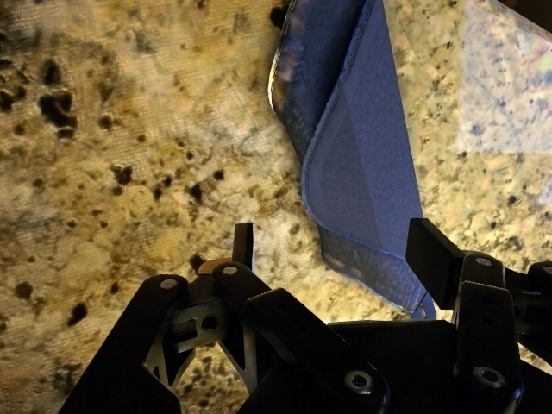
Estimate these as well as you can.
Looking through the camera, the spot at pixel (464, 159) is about 29.6 centimetres away.
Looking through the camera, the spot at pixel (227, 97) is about 23.4 centimetres away.
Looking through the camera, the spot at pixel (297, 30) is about 22.7 centimetres away.
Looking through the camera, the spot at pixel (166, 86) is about 22.3 centimetres away.
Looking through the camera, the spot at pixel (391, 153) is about 26.5 centimetres away.
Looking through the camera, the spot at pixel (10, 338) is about 24.5 centimetres away.
